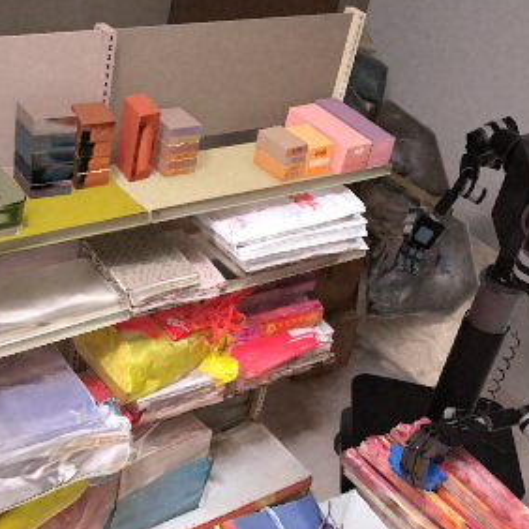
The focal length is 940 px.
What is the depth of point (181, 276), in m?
2.617
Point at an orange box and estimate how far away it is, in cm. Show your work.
Position in the image: (314, 164)
Endpoints: (305, 123), (322, 174)
Span in pixels = √((322 − 305)² + (174 − 123)²) = 54 px
True span ≈ 16.5 cm
Depth = focal length × true span ÷ span in pixels = 940 × 16.5 ÷ 54 = 287.2 cm
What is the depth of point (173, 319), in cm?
282.5
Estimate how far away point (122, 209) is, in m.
2.428
